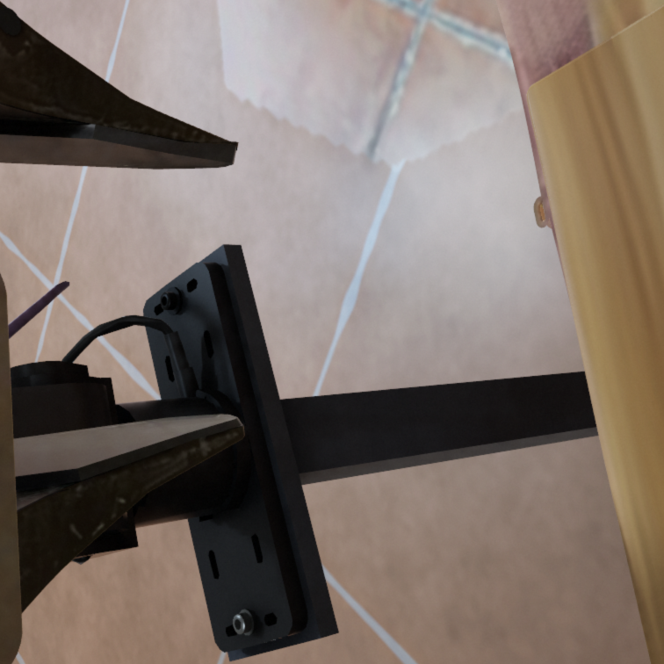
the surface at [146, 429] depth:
9.1 inches
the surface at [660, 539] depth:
15.6 inches
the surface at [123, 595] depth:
61.6 inches
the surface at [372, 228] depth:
45.8 inches
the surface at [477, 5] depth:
41.2 inches
